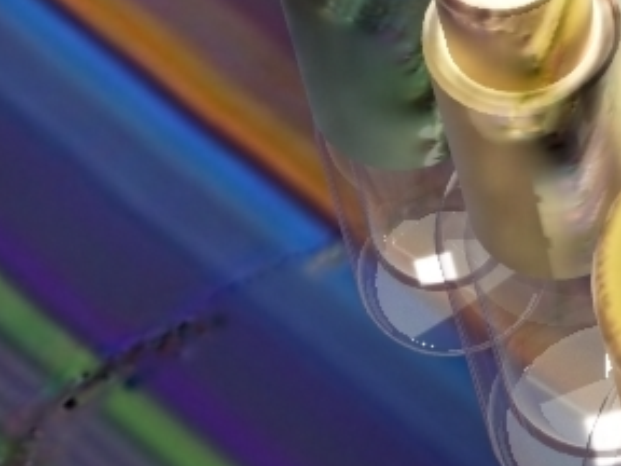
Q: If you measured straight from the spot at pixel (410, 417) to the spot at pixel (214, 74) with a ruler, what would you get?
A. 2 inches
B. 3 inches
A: A
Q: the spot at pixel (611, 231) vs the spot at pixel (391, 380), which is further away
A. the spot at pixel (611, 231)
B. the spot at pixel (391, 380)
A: B
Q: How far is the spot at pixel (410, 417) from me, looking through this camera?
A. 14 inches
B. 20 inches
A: B
